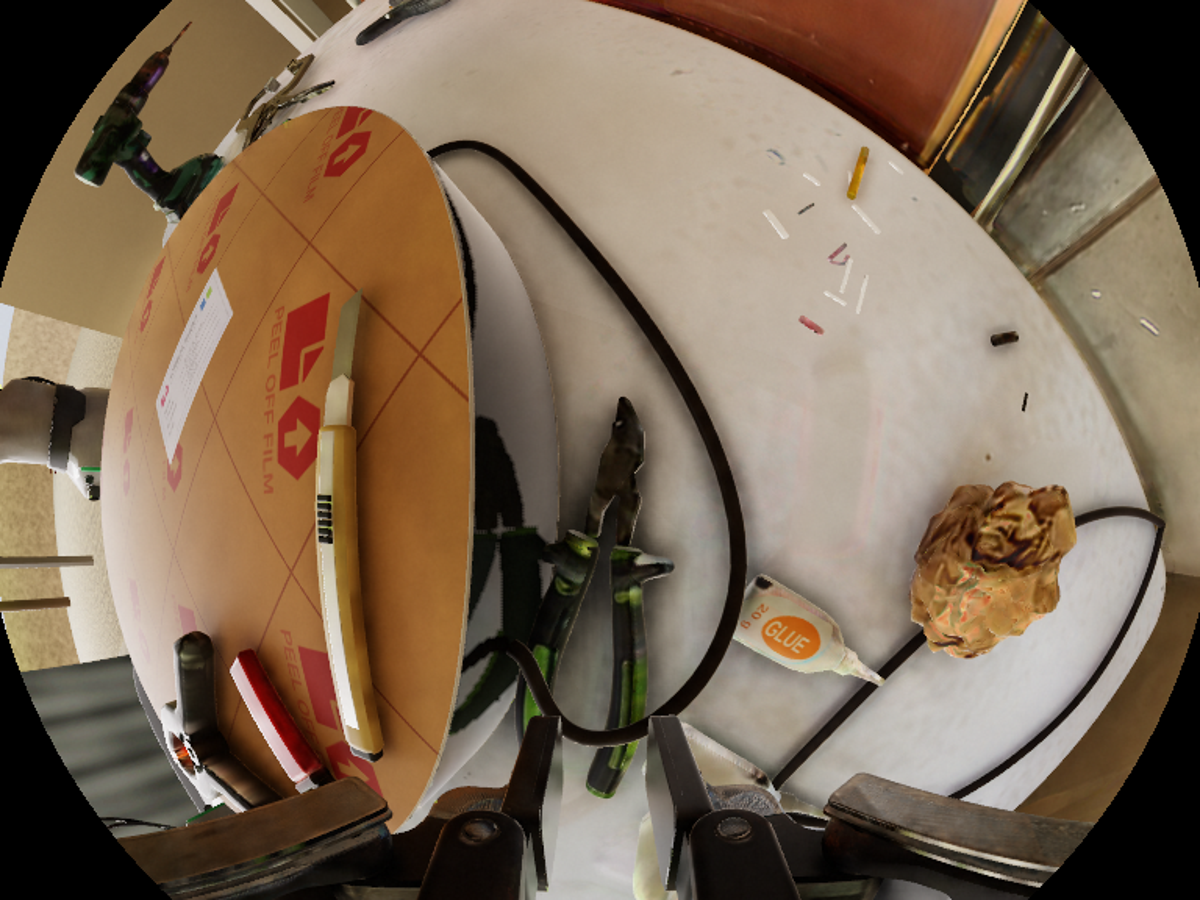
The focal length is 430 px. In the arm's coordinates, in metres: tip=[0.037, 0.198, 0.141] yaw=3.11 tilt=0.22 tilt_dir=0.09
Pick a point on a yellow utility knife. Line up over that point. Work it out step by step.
Yellow utility knife: pixel (333, 555)
Spot straight below the gripper: (649, 629)
Error right in the picture ≈ -0.086 m
Error up in the picture ≈ 0.039 m
Picture right, in the arm's axes = (cos(yaw), sin(yaw)) = (cos(3.11), sin(3.11)) = (-1.000, 0.032)
Picture up, in the arm's axes = (-sin(yaw), cos(yaw)) = (-0.032, -1.000)
Move = error right × picture right + error up × picture up = -0.086 × (-1.000, 0.032) + 0.039 × (-0.032, -1.000) = (0.085, -0.042) m
Goal = tip + move = (0.037, 0.198) + (0.085, -0.042) = (0.122, 0.156) m
Length of the move = √(0.085² + (-0.042)²) = 0.095 m
Lined up already (within 0.02 m)? 0.095 ≥ 0.02, so no
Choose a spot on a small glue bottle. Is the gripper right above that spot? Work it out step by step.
Small glue bottle: pixel (813, 649)
Spot straight below the gripper: (649, 629)
Error right in the picture ≈ 0.068 m
Error up in the picture ≈ -0.005 m
Picture right, in the arm's axes = (cos(yaw), sin(yaw)) = (cos(3.11), sin(3.11)) = (-1.000, 0.032)
Picture up, in the arm's axes = (-sin(yaw), cos(yaw)) = (-0.032, -1.000)
Move = error right × picture right + error up × picture up = 0.068 × (-1.000, 0.032) + (-0.005) × (-0.032, -1.000) = (-0.068, 0.007) m
Goal = tip + move = (0.037, 0.198) + (-0.068, 0.007) = (-0.031, 0.205) m
Length of the move = √((-0.068)² + 0.007²) = 0.068 m
Lined up (within 0.02 m)? 0.068 ≥ 0.02, so no
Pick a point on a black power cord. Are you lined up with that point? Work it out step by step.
Black power cord: pixel (577, 235)
Spot straight below the gripper: (649, 629)
Error right in the picture ≈ -0.032 m
Error up in the picture ≈ 0.182 m
Picture right, in the arm's axes = (cos(yaw), sin(yaw)) = (cos(3.11), sin(3.11)) = (-1.000, 0.032)
Picture up, in the arm's axes = (-sin(yaw), cos(yaw)) = (-0.032, -1.000)
Move = error right × picture right + error up × picture up = -0.032 × (-1.000, 0.032) + 0.182 × (-0.032, -1.000) = (0.026, -0.183) m
Goal = tip + move = (0.037, 0.198) + (0.026, -0.183) = (0.063, 0.015) m
Length of the move = √(0.026² + (-0.183)²) = 0.185 m
Lined up (within 0.02 m)? 0.185 ≥ 0.02, so no
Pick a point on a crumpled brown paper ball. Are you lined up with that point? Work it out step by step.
Crumpled brown paper ball: pixel (971, 546)
Spot straight below the gripper: (649, 629)
Error right in the picture ≈ 0.122 m
Error up in the picture ≈ 0.038 m
Picture right, in the arm's axes = (cos(yaw), sin(yaw)) = (cos(3.11), sin(3.11)) = (-1.000, 0.032)
Picture up, in the arm's axes = (-sin(yaw), cos(yaw)) = (-0.032, -1.000)
Move = error right × picture right + error up × picture up = 0.122 × (-1.000, 0.032) + 0.038 × (-0.032, -1.000) = (-0.123, -0.034) m
Goal = tip + move = (0.037, 0.198) + (-0.123, -0.034) = (-0.086, 0.164) m
Length of the move = √((-0.123)² + (-0.034)²) = 0.128 m
Lined up (within 0.02 m)? 0.128 ≥ 0.02, so no
